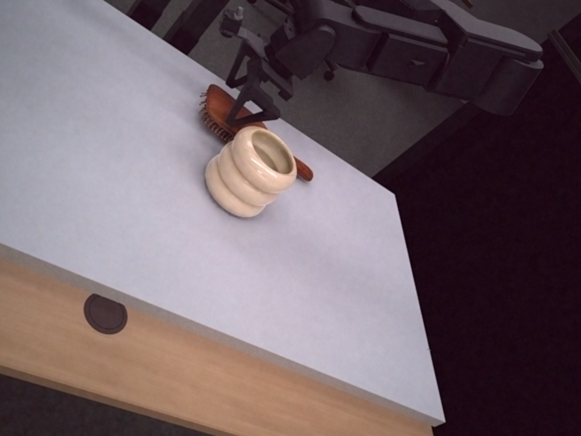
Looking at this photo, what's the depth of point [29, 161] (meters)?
0.63 m
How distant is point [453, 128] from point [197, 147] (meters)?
1.67 m
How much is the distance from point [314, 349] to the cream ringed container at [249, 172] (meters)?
0.25 m
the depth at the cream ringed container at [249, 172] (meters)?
0.76 m
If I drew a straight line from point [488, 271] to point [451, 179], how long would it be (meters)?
0.50 m
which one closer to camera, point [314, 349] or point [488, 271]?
Point [314, 349]
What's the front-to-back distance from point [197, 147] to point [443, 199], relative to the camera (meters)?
1.63 m
